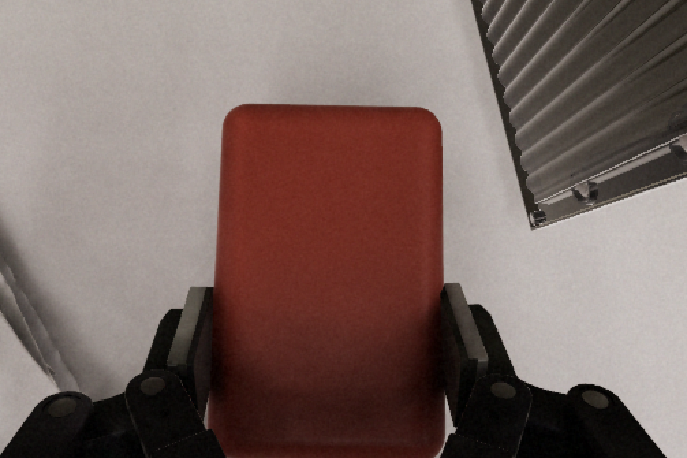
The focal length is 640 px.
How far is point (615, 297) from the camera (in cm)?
37.3
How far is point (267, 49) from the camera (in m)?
0.394
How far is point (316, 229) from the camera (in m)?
0.177
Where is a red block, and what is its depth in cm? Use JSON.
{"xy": [346, 309], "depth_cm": 17.3}
